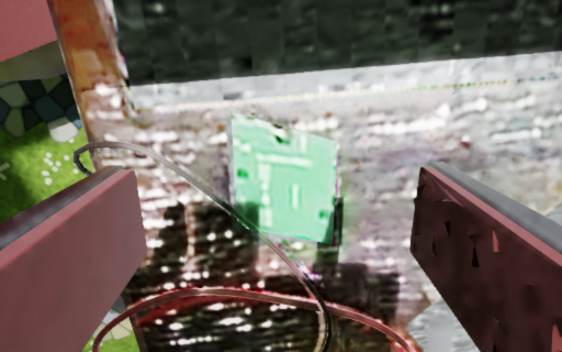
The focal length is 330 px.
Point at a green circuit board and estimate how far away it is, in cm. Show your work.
Position in the image: (283, 167)
Edge pixels: (279, 234), (284, 126)
Size in pixels = √((284 - 279)² + (234 - 126)²) = 108 px
Physical size ≈ 4.6 cm
Depth = focal length × physical size / size in pixels = 330 × 4.6 / 108 = 14.1 cm
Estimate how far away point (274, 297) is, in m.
0.155
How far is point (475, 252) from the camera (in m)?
0.053
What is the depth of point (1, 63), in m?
0.488
